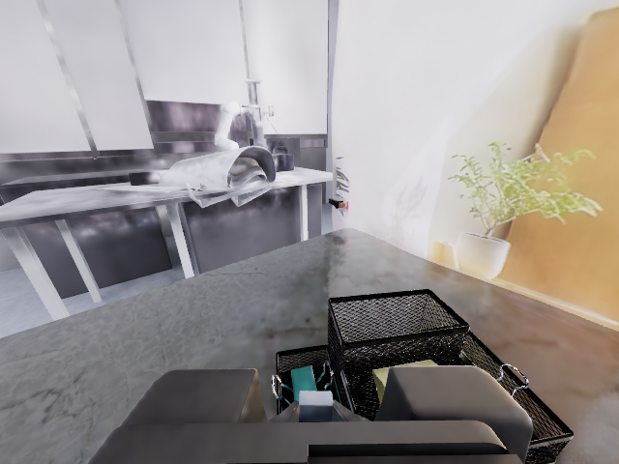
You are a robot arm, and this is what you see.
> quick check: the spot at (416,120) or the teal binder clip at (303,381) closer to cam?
The teal binder clip at (303,381).
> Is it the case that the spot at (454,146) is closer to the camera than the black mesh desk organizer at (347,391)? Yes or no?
No.
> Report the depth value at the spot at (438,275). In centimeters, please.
40.7cm.
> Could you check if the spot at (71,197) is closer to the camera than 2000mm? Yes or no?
Yes.
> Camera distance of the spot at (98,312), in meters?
0.335m.
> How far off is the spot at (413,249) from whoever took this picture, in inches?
18.9in.
